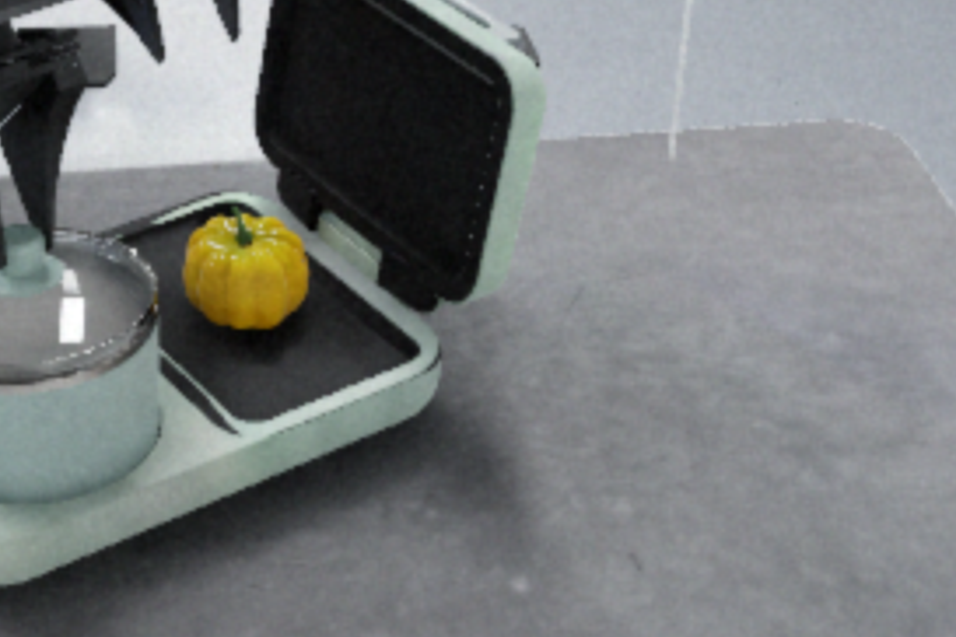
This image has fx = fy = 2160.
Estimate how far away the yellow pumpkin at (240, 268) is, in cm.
140.0
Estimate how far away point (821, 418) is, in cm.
143.3
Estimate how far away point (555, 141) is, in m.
1.719
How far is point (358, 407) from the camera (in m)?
1.353
